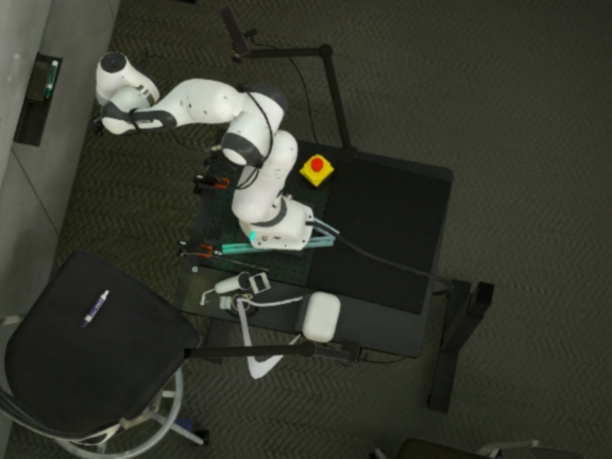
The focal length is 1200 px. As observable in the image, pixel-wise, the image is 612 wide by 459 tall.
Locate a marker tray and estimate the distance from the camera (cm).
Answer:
(34,129), 368.4 cm

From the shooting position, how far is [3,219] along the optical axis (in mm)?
3709

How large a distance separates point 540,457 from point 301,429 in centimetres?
100.2

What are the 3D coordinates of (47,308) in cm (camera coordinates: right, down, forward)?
(-78.6, 24.0, 363.1)

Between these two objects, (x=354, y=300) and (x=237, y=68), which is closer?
(x=354, y=300)

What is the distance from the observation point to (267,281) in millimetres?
3587

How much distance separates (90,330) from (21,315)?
0.741 ft

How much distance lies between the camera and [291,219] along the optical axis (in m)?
3.544

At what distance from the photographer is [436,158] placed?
4.660 metres

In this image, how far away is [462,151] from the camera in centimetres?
467.4

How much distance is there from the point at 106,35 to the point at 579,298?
207.7 cm

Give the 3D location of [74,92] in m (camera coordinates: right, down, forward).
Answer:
(-0.839, -0.496, 4.342)

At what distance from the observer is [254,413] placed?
4327 mm

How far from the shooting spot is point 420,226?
3.663 metres

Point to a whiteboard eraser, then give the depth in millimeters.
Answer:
(35, 94), 3676 millimeters

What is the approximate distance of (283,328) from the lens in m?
3.565

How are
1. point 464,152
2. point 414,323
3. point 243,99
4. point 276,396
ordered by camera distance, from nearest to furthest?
point 243,99 → point 414,323 → point 276,396 → point 464,152

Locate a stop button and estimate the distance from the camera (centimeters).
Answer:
(321, 166), 363.2 centimeters

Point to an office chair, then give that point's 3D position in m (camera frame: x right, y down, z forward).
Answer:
(118, 351), at (-0.564, 0.366, 3.605)

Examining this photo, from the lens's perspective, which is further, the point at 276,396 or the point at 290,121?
the point at 290,121

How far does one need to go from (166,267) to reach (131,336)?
34.77 inches
